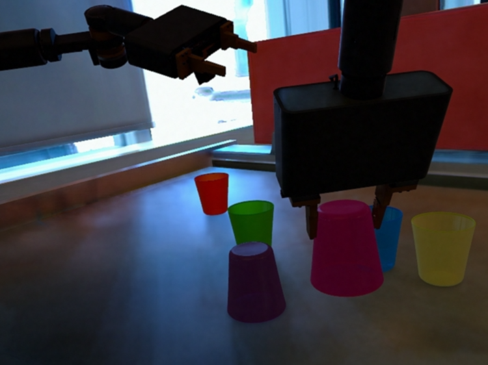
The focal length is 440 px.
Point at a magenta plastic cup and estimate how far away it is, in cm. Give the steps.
Location: (353, 254)
Endpoints: (347, 199), (347, 296)
Span in pixels = 296 - 199 = 97 px
Actual span: about 10.3 cm
Depth = focal length * actual span / span in pixels = 440 * 10.3 / 97 = 46.7 cm
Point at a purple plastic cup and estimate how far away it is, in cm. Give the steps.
Location: (263, 280)
Endpoints: (256, 241), (256, 322)
Span in pixels = 322 - 241 = 81 px
Actual span: about 10.3 cm
Depth = focal length * actual span / span in pixels = 440 * 10.3 / 81 = 56.0 cm
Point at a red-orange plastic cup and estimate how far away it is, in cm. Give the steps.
Location: (217, 185)
Endpoints: (198, 194), (228, 194)
Span in pixels = 228 - 198 = 30 px
Actual span: about 6.7 cm
Depth = focal length * actual span / span in pixels = 440 * 6.7 / 30 = 98.3 cm
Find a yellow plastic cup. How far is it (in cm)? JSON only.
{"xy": [437, 251], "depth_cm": 56.6}
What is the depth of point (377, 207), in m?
0.449
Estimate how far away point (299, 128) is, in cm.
34.9
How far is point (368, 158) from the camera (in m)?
0.382
